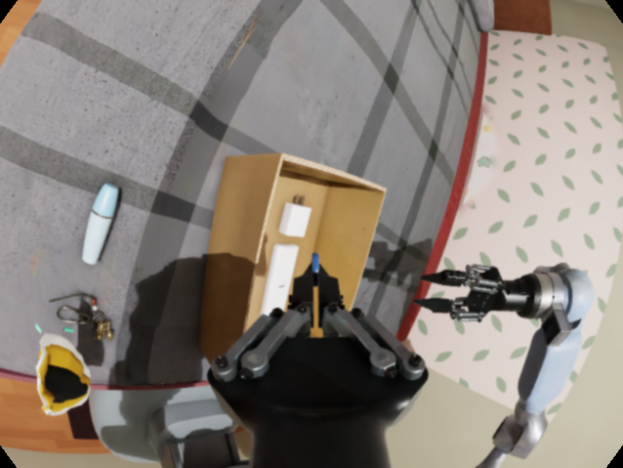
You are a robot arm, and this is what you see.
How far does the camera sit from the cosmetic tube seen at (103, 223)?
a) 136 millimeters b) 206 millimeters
b
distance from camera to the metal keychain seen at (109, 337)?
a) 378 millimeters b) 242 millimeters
b
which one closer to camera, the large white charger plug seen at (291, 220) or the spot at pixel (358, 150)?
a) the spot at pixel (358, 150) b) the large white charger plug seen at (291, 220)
b
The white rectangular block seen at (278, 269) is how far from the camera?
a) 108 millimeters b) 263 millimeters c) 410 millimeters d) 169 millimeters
c
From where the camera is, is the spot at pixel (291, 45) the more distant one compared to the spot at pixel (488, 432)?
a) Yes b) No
b
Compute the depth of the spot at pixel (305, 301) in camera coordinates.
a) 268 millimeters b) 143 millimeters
b
